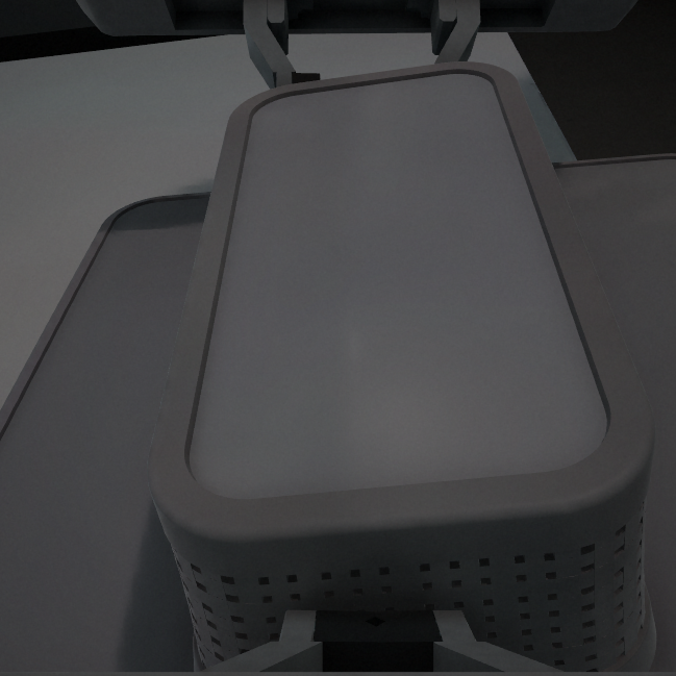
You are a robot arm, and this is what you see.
Need depth of the spot at [479, 278] from the camera. Round it. -> 6 inches.
Distance between the spot at [647, 539] and the spot at [625, 547] please
Round it. -> 3 inches.
Depth reading at the spot at [304, 543]? Round it. -> 5 inches.
Tell me the distance between the camera and the spot at [240, 193]. Round it. -> 8 inches.
Tell me the distance from the viewpoint to the spot at [647, 539]. Round it. -> 7 inches.
